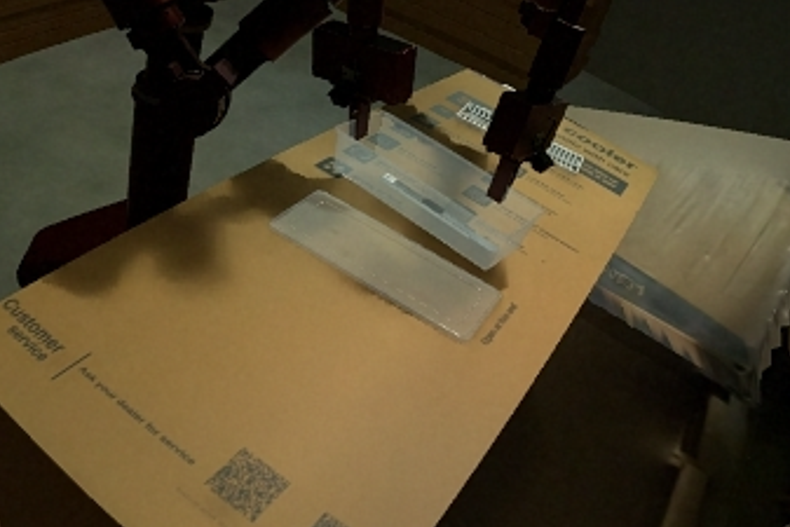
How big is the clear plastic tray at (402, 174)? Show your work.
True span: about 29.2 cm
Edges: (341, 124), (520, 243)
Apparent span = sqrt((520 - 341)^2 + (243 - 124)^2) = 215 px
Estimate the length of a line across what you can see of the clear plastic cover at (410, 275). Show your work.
True span: about 28.7 cm
Edges: (294, 206), (485, 319)
Apparent span = sqrt((485 - 294)^2 + (319 - 206)^2) = 222 px
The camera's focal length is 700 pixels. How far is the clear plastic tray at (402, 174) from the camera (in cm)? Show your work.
Depth = focal length * true span / apparent span = 700 * 29.2 / 215 = 95.1 cm
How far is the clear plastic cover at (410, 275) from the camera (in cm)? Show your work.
Depth = focal length * true span / apparent span = 700 * 28.7 / 222 = 90.5 cm
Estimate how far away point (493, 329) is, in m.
0.84
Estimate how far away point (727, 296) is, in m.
2.04
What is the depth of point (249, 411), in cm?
65.8
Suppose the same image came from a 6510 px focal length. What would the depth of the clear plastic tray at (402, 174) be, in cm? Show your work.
Depth = focal length * true span / apparent span = 6510 * 29.2 / 215 = 884.1 cm
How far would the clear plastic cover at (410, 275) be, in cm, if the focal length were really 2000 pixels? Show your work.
Depth = focal length * true span / apparent span = 2000 * 28.7 / 222 = 258.6 cm
